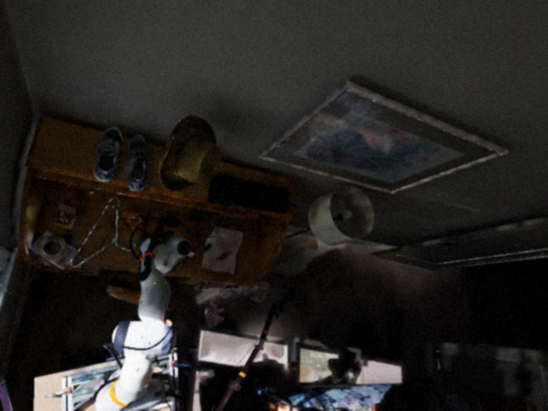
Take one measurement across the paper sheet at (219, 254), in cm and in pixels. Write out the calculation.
Actual size: about 26.2 cm
Edge pixels: (216, 271), (226, 228)
Size in pixels = sqrt((226 - 216)^2 + (271 - 228)^2) = 44 px
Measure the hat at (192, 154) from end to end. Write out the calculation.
Actual size: about 31.0 cm
Edge pixels: (174, 191), (208, 123)
Size in pixels = sqrt((208 - 174)^2 + (191 - 123)^2) = 76 px
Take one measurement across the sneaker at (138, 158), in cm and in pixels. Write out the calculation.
Actual size: about 26.6 cm
Edge pixels: (137, 191), (139, 134)
Size in pixels = sqrt((139 - 137)^2 + (191 - 134)^2) = 57 px
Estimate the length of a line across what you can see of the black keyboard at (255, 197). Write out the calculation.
Actual size: about 14.4 cm
Edge pixels: (254, 208), (259, 182)
Size in pixels = sqrt((259 - 254)^2 + (208 - 182)^2) = 26 px
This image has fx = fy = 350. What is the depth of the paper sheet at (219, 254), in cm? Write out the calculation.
Distance from the camera = focal length * actual size / size in pixels = 350 * 26.2 / 44 = 208.4 cm
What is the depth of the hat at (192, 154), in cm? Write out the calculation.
Distance from the camera = focal length * actual size / size in pixels = 350 * 31.0 / 76 = 142.8 cm
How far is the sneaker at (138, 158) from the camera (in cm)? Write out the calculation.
Distance from the camera = focal length * actual size / size in pixels = 350 * 26.6 / 57 = 163.3 cm
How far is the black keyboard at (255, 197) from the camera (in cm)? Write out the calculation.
Distance from the camera = focal length * actual size / size in pixels = 350 * 14.4 / 26 = 193.8 cm
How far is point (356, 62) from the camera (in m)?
1.141
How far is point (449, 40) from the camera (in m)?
1.038
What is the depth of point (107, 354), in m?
2.028
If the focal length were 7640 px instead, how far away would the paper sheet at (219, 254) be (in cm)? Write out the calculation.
Distance from the camera = focal length * actual size / size in pixels = 7640 * 26.2 / 44 = 4549.3 cm
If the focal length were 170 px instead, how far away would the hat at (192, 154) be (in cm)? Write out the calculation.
Distance from the camera = focal length * actual size / size in pixels = 170 * 31.0 / 76 = 69.3 cm
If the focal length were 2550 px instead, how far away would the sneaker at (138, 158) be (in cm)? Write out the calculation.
Distance from the camera = focal length * actual size / size in pixels = 2550 * 26.6 / 57 = 1190.0 cm
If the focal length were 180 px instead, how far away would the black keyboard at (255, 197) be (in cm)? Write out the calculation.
Distance from the camera = focal length * actual size / size in pixels = 180 * 14.4 / 26 = 99.7 cm
